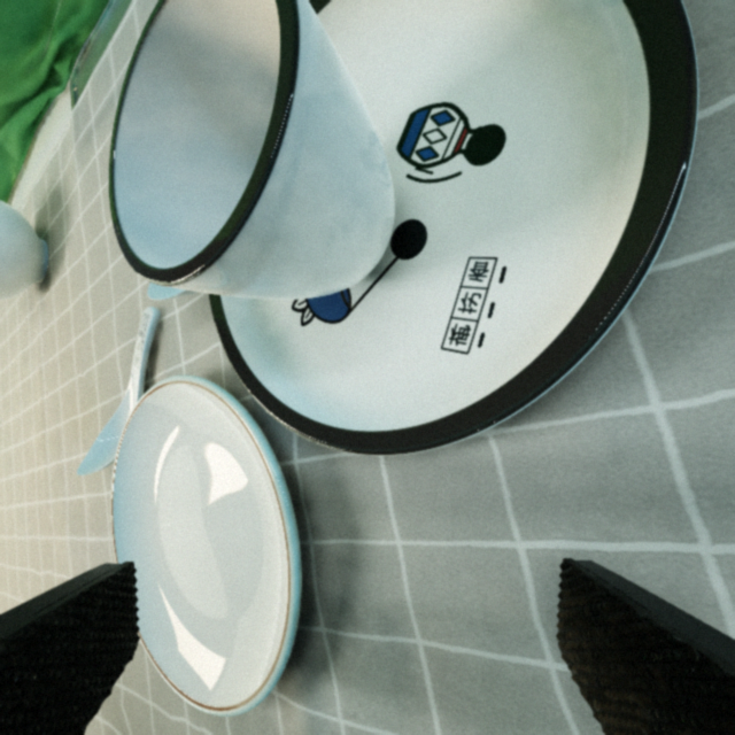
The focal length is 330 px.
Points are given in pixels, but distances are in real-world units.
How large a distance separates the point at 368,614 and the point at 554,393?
121 millimetres

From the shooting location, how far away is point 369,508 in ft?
0.474

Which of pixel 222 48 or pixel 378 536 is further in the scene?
pixel 378 536

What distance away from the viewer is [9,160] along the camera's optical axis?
42.7cm

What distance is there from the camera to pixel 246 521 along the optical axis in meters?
0.177

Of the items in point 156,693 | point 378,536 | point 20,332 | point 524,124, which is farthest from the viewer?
point 20,332

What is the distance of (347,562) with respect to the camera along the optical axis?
14.8cm

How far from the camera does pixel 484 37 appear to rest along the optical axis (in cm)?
11.4

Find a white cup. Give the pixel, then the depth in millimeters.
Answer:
(248, 149), 119 millimeters

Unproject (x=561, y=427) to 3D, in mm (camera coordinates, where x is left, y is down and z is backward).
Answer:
(-63, 20, -106)

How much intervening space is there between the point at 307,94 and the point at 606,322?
8.4 cm

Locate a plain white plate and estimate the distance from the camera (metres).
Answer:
[183,451], 0.211 metres

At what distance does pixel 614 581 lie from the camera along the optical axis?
0.199ft

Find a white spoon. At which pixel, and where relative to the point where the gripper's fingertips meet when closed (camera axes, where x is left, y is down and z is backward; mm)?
(100,454), offset (199, 15, -176)

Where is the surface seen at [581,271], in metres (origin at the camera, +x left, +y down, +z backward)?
(-0.061, -0.027, -0.093)

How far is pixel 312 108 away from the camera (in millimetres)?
63

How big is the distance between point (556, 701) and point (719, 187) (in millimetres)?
162

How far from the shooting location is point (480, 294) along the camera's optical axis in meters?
0.114

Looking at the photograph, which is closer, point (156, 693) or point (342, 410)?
point (342, 410)

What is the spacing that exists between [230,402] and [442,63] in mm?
170
